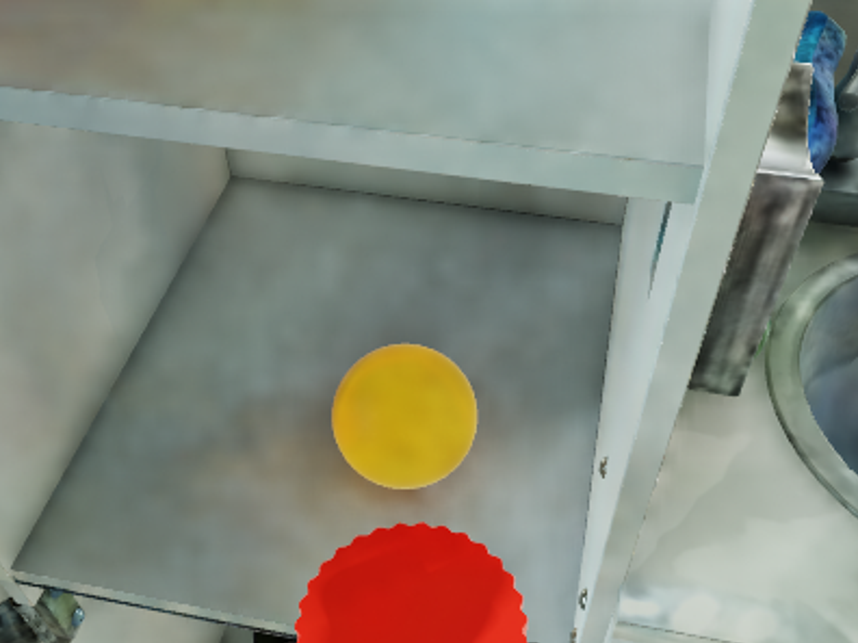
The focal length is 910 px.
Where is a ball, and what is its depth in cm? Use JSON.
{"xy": [386, 431], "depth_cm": 36.7}
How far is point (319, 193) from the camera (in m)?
0.545
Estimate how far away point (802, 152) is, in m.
0.205
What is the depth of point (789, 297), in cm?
36.0
